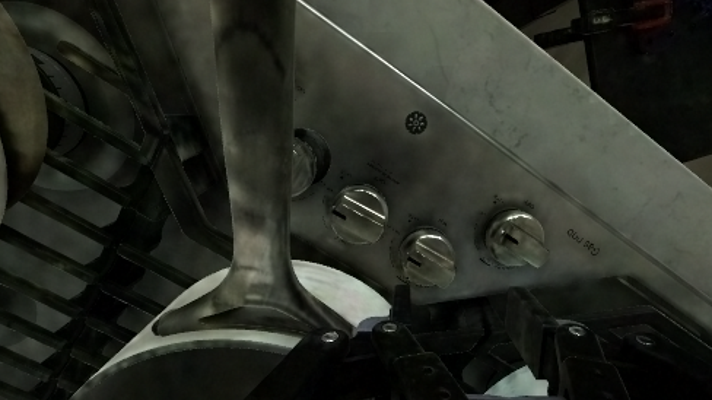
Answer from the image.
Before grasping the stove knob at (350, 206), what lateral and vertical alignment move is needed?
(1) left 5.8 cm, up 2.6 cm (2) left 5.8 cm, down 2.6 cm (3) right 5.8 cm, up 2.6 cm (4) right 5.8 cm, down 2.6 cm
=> 1
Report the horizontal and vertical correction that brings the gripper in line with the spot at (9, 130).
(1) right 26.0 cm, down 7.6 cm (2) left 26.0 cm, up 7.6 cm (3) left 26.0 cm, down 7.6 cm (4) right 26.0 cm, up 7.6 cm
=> 2
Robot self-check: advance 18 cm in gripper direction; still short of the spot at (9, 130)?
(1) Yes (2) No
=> 2
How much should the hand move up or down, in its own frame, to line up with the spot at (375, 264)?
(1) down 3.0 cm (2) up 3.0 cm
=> 1
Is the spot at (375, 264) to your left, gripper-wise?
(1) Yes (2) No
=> 1
